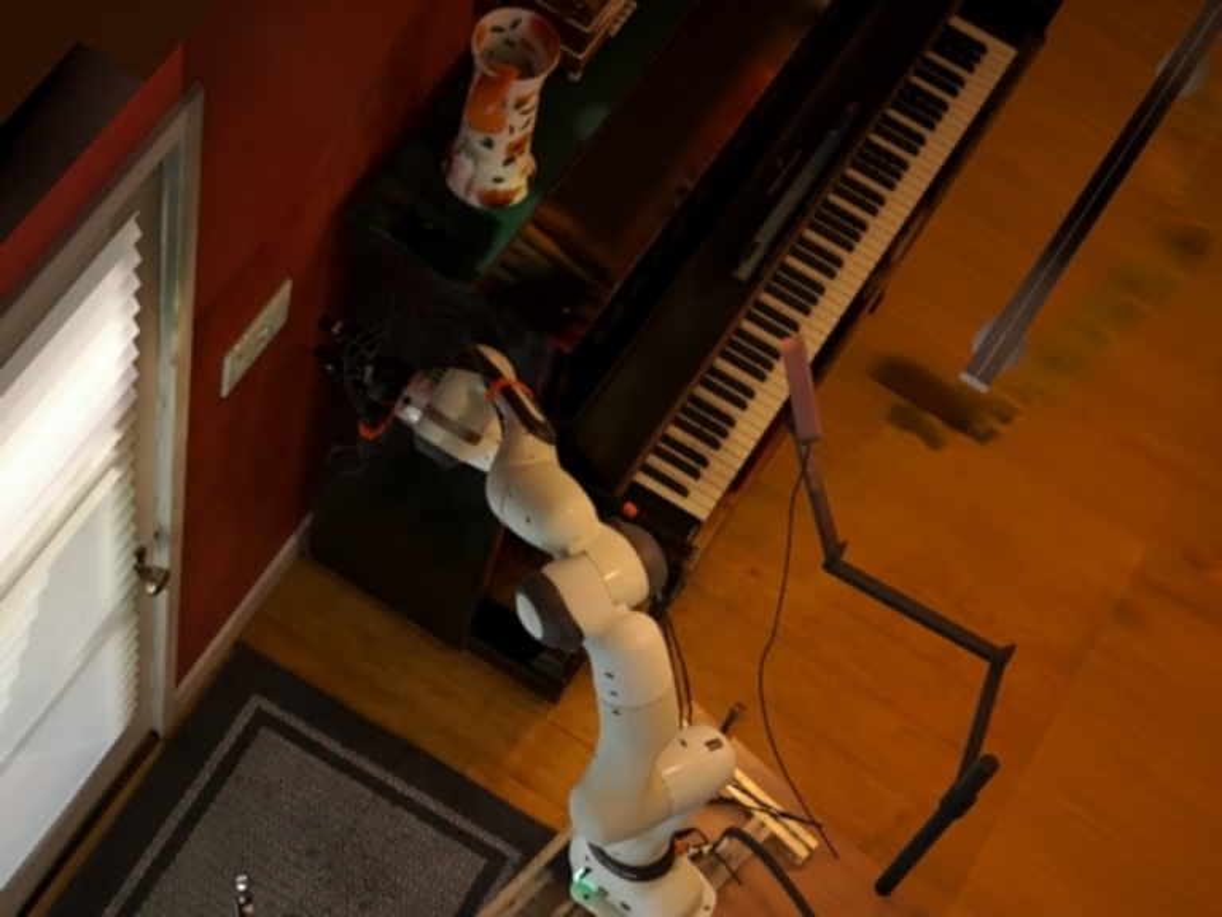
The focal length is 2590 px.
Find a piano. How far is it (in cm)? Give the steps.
Location: (575, 274)
Edges: (610, 117), (696, 182)
Apparent size = √((696 - 610)² + (182 - 117)²) = 108 px
Real size ≈ 17.2 cm
Distance from the camera = focal length · real size / apparent size = 2590 · 17.2 / 108 = 412.5 cm
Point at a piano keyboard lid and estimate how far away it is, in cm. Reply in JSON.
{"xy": [691, 311], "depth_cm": 444.5}
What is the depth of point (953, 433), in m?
5.450
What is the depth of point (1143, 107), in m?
3.134
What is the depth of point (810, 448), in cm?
392.2
